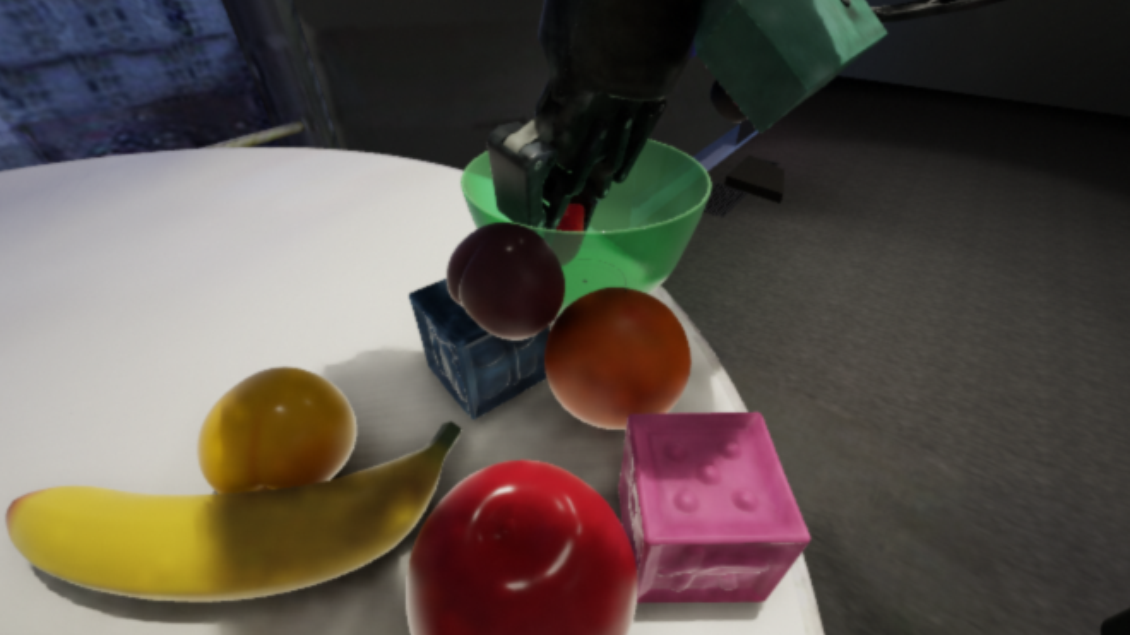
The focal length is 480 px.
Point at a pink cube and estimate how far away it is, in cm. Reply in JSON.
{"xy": [728, 540], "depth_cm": 15.2}
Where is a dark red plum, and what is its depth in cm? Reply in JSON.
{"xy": [485, 266], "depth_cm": 19.3}
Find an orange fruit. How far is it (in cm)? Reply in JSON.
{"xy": [606, 373], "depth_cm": 20.6}
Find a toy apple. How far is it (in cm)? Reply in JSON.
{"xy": [540, 613], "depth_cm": 12.3}
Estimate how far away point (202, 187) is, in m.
0.47
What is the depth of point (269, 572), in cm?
17.0
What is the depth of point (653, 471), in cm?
17.3
